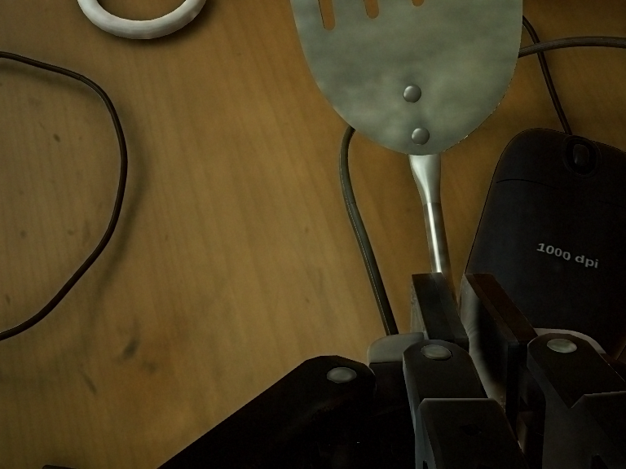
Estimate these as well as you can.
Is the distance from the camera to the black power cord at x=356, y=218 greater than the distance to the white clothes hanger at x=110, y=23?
No.
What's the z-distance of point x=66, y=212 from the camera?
279 millimeters.
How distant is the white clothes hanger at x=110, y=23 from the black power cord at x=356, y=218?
149 millimeters.
